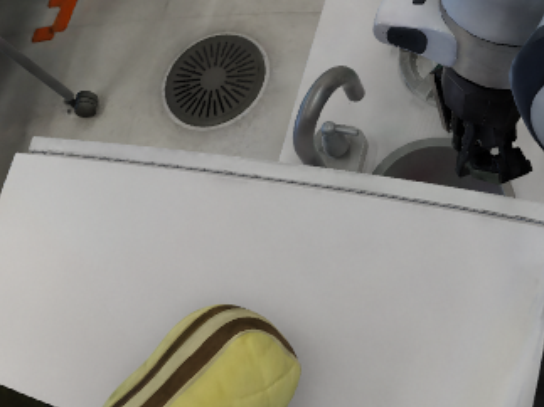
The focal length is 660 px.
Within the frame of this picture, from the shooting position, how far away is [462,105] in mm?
485

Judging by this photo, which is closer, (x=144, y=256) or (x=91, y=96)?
(x=144, y=256)

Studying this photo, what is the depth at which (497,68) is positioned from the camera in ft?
1.39

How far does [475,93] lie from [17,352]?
0.35 metres

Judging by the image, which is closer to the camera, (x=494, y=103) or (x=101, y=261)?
(x=101, y=261)

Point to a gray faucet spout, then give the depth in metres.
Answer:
(305, 140), 0.594 metres

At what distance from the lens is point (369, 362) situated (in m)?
0.27

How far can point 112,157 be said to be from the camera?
34.7cm

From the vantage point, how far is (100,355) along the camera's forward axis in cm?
30.9

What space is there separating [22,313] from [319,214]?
0.547ft

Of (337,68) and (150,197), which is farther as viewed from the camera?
(337,68)

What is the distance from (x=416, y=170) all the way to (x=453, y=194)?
457mm

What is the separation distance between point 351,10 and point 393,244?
581mm

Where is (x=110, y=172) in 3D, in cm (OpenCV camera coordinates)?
(-8.6, -1.8, 34.6)

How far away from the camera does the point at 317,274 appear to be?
292mm

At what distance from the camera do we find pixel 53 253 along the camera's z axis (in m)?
0.34

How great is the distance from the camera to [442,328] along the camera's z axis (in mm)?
267

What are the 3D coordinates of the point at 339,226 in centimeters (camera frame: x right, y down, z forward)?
(3.1, 1.0, 29.8)
